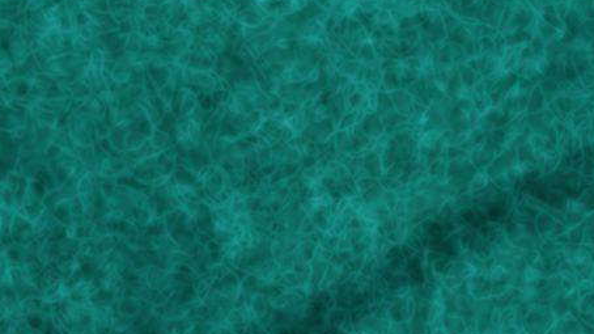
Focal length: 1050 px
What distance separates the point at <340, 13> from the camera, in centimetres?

About 8.9 cm from the camera.

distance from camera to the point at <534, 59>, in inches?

It's about 3.4 in away.

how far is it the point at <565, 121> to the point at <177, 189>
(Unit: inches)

I get 1.3 in.

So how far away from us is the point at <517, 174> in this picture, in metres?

It's about 0.088 m away.

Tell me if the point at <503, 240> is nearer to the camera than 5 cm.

no

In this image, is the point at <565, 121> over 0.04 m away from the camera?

yes

